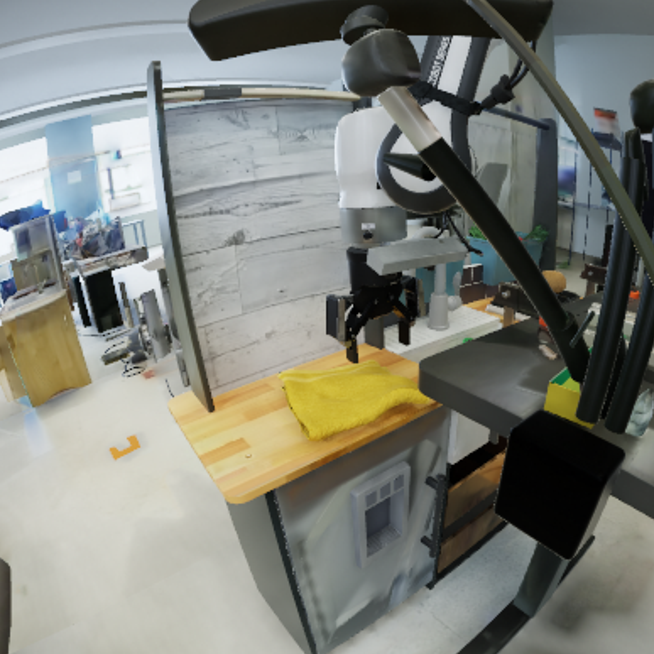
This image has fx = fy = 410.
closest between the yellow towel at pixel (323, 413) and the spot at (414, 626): The yellow towel at pixel (323, 413).
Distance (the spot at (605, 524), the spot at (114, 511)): 1589 mm.
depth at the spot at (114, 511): 1181 mm.
